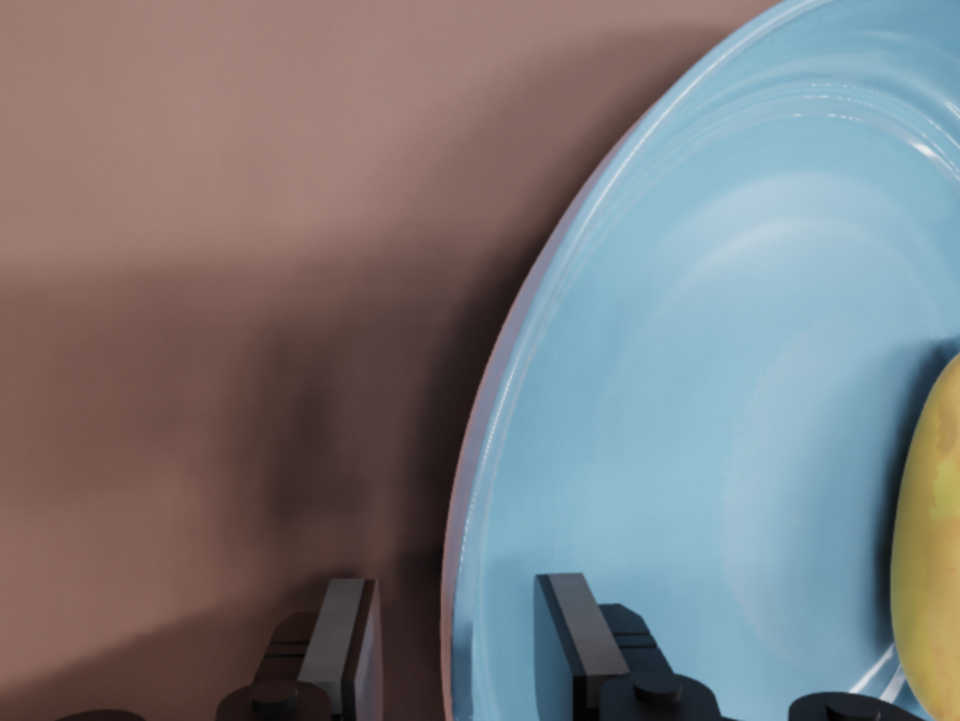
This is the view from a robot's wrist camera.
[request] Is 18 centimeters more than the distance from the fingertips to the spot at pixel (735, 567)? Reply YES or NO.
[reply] YES
